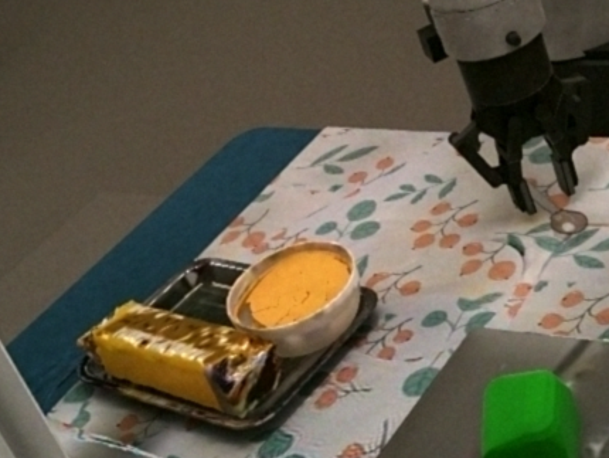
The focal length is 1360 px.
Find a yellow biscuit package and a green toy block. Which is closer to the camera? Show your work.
Yellow biscuit package: pixel (203, 359), depth ~ 111.7 cm
Green toy block: pixel (526, 411), depth ~ 91.9 cm
Depths: 91.9 < 111.7
Closer: green toy block
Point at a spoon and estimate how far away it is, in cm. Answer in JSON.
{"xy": [564, 217], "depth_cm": 121.4}
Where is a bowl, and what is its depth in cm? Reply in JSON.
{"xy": [329, 331], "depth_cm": 113.7}
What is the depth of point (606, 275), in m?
1.126
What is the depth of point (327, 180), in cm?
142.6
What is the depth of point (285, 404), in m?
1.130
